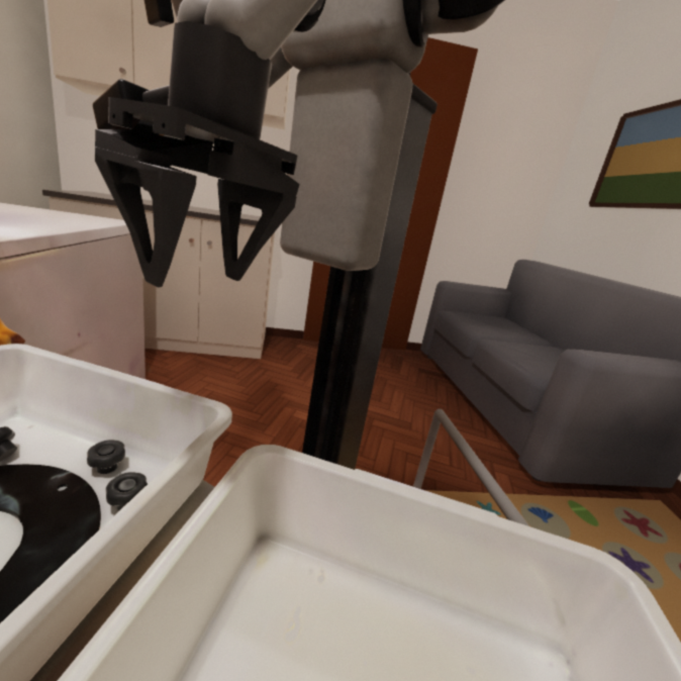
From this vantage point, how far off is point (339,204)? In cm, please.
51.7 centimetres.
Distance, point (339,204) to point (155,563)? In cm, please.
46.8 centimetres.
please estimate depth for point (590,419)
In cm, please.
147.1 centimetres.
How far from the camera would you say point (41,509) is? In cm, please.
31.0 centimetres.
